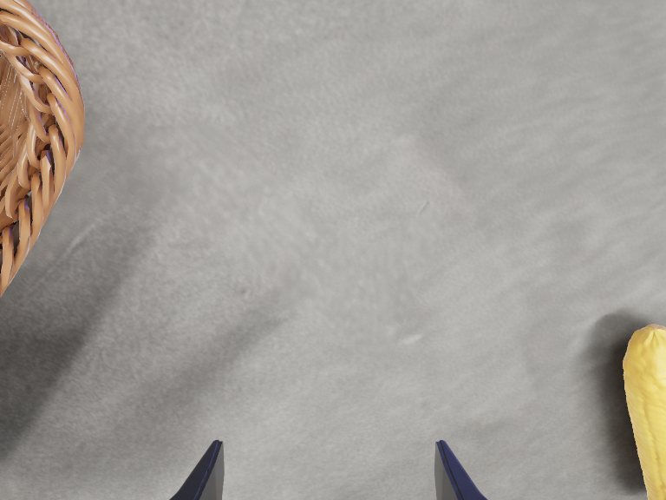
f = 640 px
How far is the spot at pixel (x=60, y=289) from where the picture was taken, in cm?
29.2 cm
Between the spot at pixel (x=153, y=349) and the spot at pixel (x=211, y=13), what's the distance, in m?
0.162 m
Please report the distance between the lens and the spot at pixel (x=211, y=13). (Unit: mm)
231 mm
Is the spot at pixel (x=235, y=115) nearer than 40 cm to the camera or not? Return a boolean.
True
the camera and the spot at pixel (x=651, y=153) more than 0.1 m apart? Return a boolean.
True
